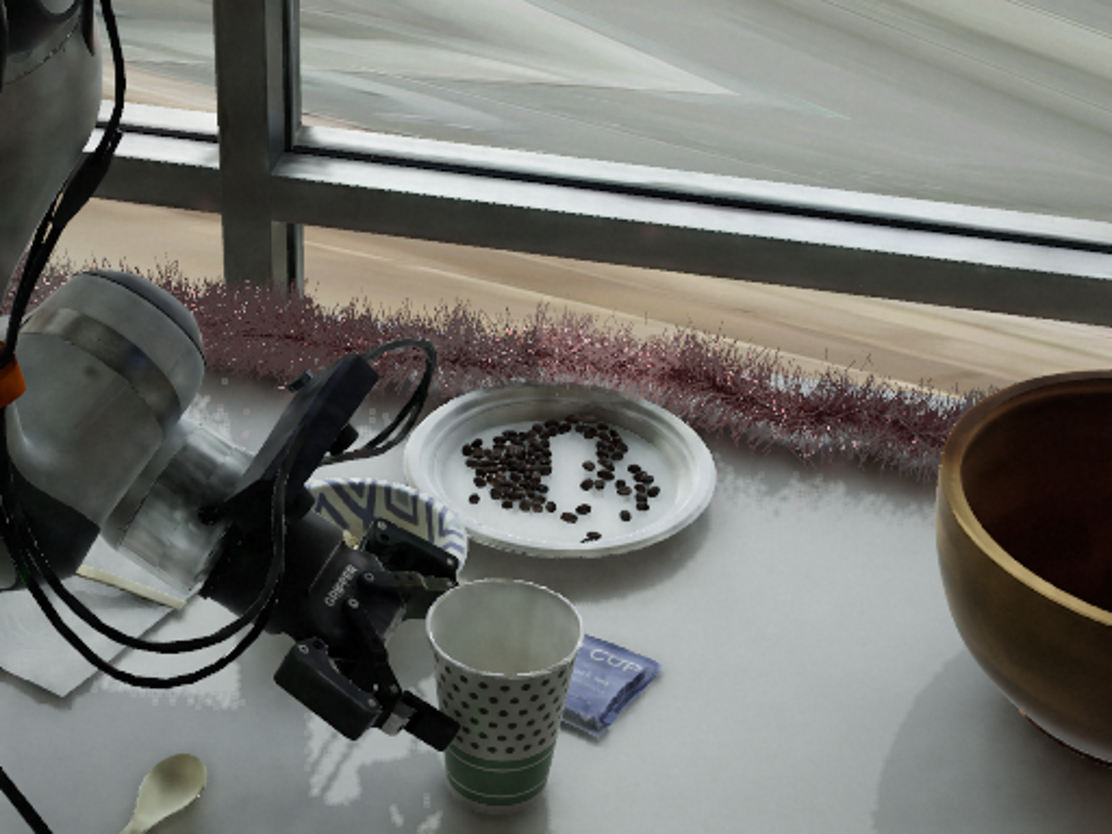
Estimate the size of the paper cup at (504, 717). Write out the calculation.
Physical size ~ 13.5 cm
Edge pixels: (504, 580), (504, 814)
Size in the image = 814 - 580 = 234 px
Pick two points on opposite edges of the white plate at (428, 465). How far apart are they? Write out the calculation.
Physical size ~ 22.2 cm
Edge pixels: (403, 469), (714, 469)
Size in the image = 714 - 403 = 311 px
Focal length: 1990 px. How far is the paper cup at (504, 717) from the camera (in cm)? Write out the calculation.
Depth = focal length * physical size / size in the image = 1990 * 13.5 / 234 = 114.8 cm
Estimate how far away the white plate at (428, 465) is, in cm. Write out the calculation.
Depth = focal length * physical size / size in the image = 1990 * 22.2 / 311 = 142.1 cm
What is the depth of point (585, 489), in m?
1.432
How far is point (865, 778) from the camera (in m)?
1.200
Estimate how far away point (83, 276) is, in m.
1.059
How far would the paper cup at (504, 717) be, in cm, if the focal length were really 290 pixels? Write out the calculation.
Depth = focal length * physical size / size in the image = 290 * 13.5 / 234 = 16.7 cm
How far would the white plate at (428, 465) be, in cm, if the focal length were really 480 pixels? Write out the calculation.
Depth = focal length * physical size / size in the image = 480 * 22.2 / 311 = 34.3 cm
